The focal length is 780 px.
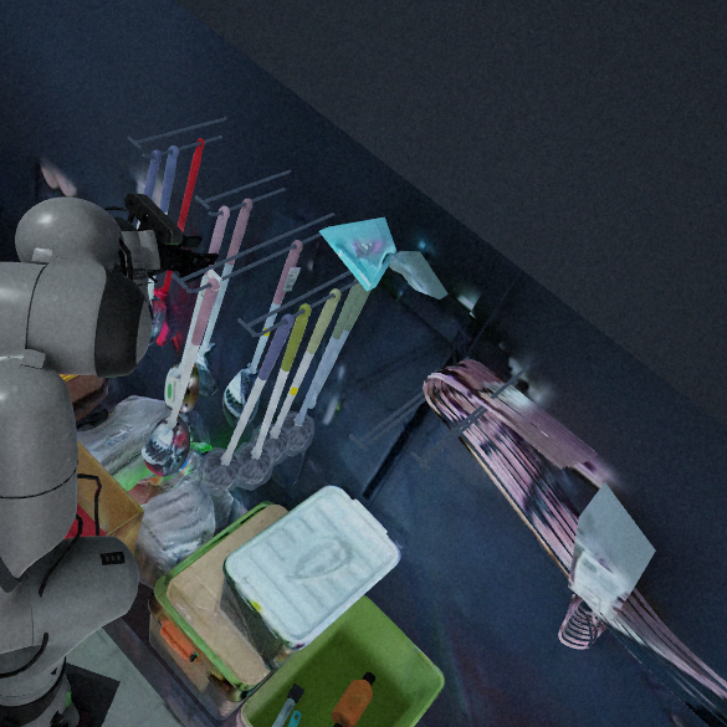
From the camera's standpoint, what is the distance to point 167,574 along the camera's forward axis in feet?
5.521

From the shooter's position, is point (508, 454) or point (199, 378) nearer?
point (508, 454)

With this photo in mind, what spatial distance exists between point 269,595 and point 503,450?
54.7 cm

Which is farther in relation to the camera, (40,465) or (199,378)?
(199,378)

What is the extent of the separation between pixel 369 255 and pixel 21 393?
685mm

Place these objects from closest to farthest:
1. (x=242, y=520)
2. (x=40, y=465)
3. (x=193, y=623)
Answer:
(x=40, y=465) < (x=193, y=623) < (x=242, y=520)

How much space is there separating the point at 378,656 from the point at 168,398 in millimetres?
800

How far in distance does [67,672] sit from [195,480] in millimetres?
647

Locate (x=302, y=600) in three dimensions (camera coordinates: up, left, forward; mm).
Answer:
(-459, 118, 1509)

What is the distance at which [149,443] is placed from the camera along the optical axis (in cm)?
155.7

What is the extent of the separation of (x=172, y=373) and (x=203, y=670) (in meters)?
0.631

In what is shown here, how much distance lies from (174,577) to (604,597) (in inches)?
36.25

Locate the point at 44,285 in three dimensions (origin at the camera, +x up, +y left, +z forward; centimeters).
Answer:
(7.7, 31.4, 75.5)

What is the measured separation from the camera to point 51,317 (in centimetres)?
74.7

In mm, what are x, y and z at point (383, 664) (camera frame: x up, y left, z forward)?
(-721, -47, 1879)

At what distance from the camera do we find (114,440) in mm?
1948

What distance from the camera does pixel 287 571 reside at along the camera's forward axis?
1.540 m

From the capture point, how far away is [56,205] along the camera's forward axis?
0.812 metres

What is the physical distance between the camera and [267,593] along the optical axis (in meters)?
1.494

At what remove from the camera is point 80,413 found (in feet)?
6.275

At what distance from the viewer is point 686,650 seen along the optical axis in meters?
1.303

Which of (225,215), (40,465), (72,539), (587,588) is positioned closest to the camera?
(40,465)

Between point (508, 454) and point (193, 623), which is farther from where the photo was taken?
point (193, 623)
